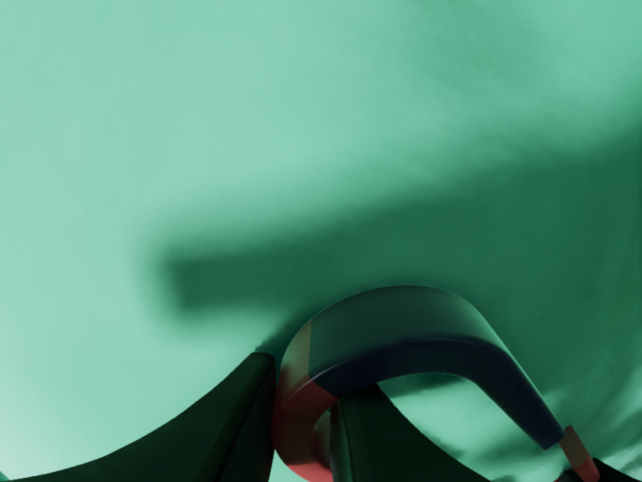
how far between point (405, 435) and the magnet @ (410, 335)
Measure in inches. Tell me briefly. Answer: About 0.7 inches, straight-line.
Estimate the camera's range to the magnet @ (410, 335). Measure in inches. Tell me briefly. Answer: Estimated at 2.1 inches.
What's the depth of point (238, 475) in this frame, in inches? Tell me briefly. Answer: It's 1.6 inches away.
Estimate, in the real 3D scene, the distance from point (263, 424) to point (238, 475). Measure in inches. Tell me briefly. Answer: roughly 0.8 inches
Find the depth of point (481, 324). Measure in inches. Tell me briefly. Answer: Roughly 2.4 inches.
How far does point (430, 309) sit from point (481, 324), in inches? Tell me briefly. Answer: Best guess: 0.5 inches.
